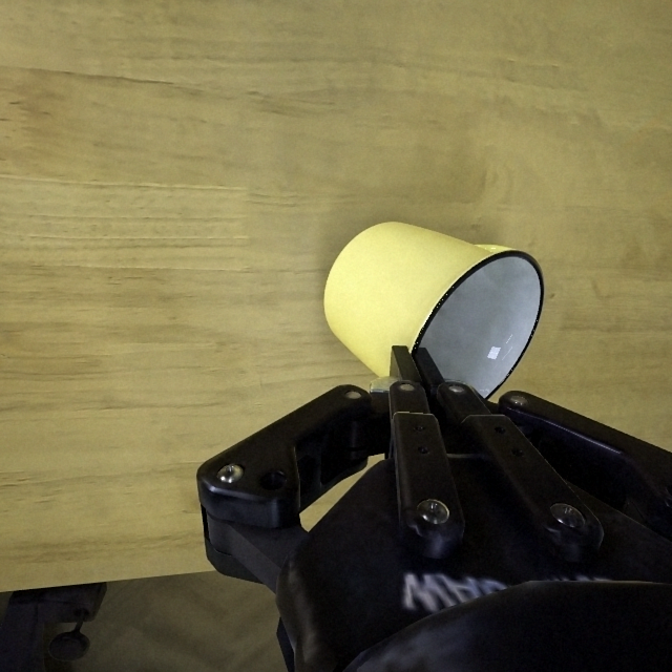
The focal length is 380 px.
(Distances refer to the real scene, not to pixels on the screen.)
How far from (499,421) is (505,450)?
0.013m

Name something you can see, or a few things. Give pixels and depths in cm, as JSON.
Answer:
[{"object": "yellow mug", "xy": [459, 309], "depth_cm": 24.4}]

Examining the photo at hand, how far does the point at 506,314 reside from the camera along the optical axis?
21.7cm

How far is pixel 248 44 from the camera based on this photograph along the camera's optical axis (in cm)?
20.6

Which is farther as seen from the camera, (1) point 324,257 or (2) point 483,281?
(1) point 324,257

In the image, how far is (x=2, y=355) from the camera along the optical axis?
0.245 metres

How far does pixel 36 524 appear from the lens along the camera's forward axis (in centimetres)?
29.5

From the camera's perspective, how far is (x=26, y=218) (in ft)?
0.721

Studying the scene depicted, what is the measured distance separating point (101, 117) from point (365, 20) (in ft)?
0.506

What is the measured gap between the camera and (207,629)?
1360 millimetres

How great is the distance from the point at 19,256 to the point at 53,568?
25.7cm

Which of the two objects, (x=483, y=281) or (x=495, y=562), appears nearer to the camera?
(x=495, y=562)

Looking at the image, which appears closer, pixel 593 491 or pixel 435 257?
pixel 593 491

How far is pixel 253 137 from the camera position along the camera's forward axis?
0.222 meters

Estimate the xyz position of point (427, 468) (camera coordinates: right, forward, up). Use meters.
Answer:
(0.020, 0.083, -0.029)

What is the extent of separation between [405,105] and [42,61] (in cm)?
19.5

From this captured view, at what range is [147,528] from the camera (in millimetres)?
312

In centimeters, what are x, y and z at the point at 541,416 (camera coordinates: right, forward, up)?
(6.1, 11.3, -2.4)
